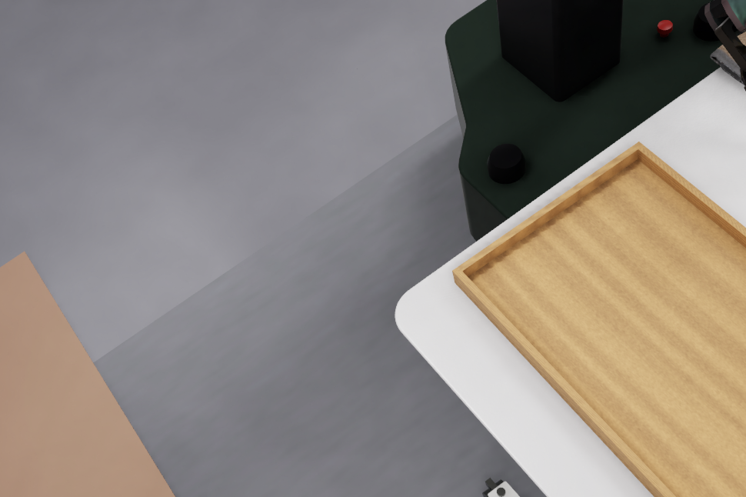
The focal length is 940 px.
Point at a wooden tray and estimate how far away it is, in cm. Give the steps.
Position in the image: (628, 155)
Edges: (463, 271), (638, 150)
Size in pixels = √((638 - 463)² + (271 - 150)²) = 213 px
Physical size ≈ 24.3 cm
Depth = focal length · physical size / size in pixels = 940 · 24.3 / 213 = 107.2 cm
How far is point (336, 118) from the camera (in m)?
2.263
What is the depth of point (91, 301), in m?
2.172
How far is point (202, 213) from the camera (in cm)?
222.0
